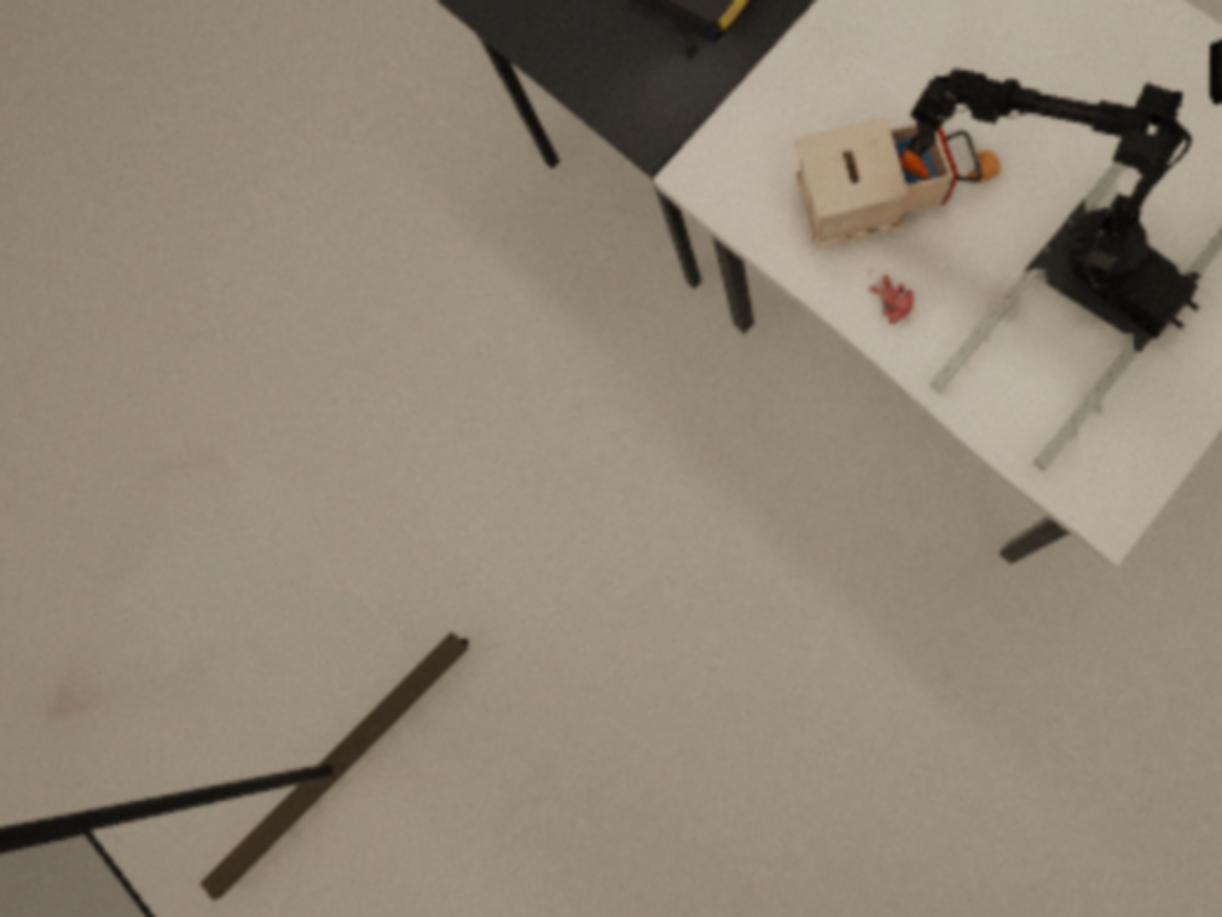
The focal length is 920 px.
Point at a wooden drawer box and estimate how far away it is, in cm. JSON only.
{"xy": [872, 175], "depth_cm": 150.3}
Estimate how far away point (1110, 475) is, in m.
1.473
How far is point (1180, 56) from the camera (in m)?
1.636
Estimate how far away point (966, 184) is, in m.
1.608
